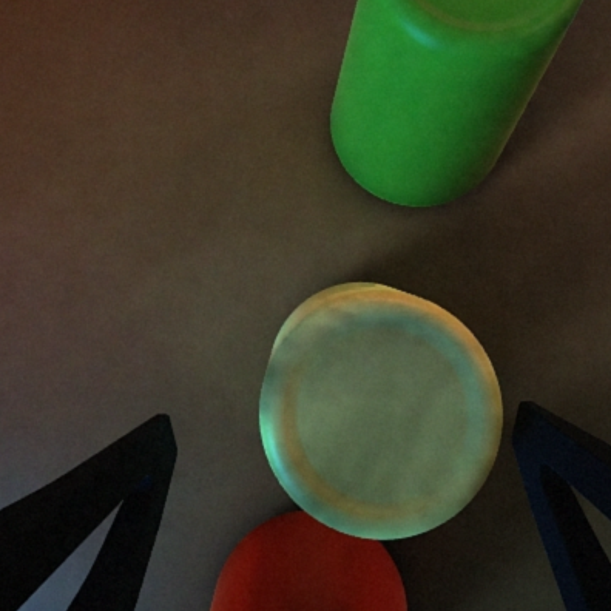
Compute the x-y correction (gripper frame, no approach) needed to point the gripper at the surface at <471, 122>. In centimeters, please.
Move the gripper 4 centimeters right and 7 centimeters up.

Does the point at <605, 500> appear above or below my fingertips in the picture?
In the picture, the point at <605, 500> is below the fingertips.

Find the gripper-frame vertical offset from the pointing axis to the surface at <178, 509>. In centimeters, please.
The up/down offset of the surface at <178, 509> from the tool axis, in the end effector's frame, is 8 centimeters down.

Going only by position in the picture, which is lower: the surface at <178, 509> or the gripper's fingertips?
In the picture, the surface at <178, 509> appears lower than the gripper's fingertips.

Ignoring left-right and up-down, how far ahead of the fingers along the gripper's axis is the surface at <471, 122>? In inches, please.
2 inches in the pointing direction.

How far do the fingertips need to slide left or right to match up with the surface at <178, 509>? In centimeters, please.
Best guess: 7 centimeters left.

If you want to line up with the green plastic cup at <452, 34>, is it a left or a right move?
From what I can see, right.

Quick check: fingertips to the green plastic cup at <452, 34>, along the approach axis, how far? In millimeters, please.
34 millimeters.

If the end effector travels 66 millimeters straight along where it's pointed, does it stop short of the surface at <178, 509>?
No.

